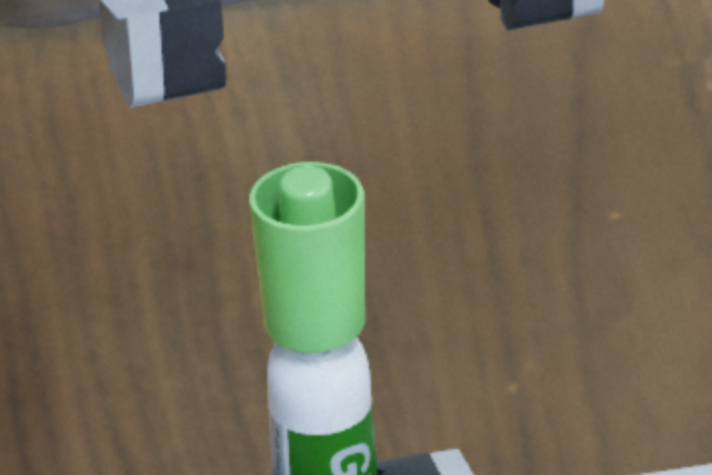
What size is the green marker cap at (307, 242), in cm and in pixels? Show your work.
Actual size ≈ 3.0 cm
Opposite edges: (307, 162), (307, 353)
Apparent size = 353 - 162 = 191 px
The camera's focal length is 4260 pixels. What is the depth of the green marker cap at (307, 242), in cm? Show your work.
Distance = focal length * actual size / apparent size = 4260 * 3.0 / 191 = 66.9 cm
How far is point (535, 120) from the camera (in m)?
0.99
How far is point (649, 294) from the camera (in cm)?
93.5
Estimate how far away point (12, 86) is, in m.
1.01
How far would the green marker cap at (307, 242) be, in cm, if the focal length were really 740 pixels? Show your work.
Distance = focal length * actual size / apparent size = 740 * 3.0 / 191 = 11.6 cm
